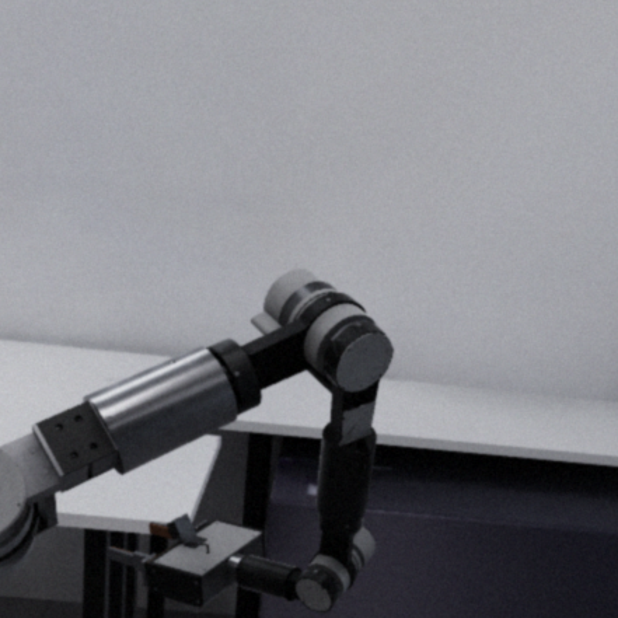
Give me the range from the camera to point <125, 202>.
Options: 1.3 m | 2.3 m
2.3 m

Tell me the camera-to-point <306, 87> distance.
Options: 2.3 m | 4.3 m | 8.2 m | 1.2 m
2.3 m

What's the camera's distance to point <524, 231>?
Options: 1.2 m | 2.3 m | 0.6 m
2.3 m

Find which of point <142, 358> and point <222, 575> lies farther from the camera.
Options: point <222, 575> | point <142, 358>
point <142, 358>

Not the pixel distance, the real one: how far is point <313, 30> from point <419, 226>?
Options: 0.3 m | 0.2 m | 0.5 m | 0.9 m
0.5 m

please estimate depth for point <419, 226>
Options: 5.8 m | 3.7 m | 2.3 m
2.3 m

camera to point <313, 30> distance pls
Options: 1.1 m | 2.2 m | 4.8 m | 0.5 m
2.2 m

